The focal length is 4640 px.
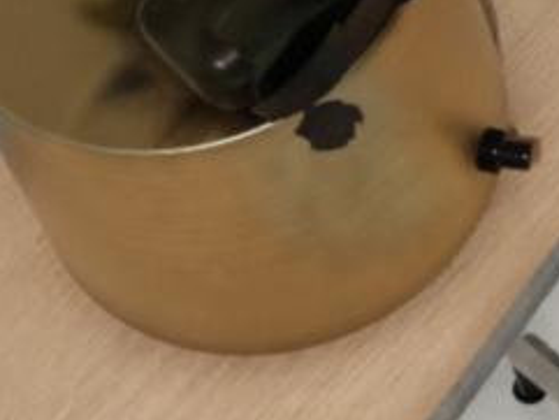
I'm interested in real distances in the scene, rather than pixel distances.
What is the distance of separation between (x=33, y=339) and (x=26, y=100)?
106 millimetres

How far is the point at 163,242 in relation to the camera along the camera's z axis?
1039mm

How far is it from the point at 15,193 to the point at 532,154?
5.18 inches

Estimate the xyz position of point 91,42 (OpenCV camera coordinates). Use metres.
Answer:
(-0.041, -0.037, 1.016)

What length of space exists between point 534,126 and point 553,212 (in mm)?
24

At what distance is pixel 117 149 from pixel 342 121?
0.163 feet

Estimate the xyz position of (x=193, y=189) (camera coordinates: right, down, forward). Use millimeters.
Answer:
(-19, -5, 1014)

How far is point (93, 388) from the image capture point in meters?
1.094

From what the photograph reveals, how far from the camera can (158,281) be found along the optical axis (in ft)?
3.477

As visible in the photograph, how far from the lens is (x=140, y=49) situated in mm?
1013

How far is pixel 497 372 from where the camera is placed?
1071mm

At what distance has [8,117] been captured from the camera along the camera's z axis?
1012mm

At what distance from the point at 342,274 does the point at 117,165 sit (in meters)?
0.077

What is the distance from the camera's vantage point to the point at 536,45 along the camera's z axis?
3.658 feet

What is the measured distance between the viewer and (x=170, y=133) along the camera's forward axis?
3.287 ft

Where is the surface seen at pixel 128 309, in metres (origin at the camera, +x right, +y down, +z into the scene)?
(-0.035, 0.023, 1.086)

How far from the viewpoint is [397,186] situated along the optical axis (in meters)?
1.046

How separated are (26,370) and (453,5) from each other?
0.144 m
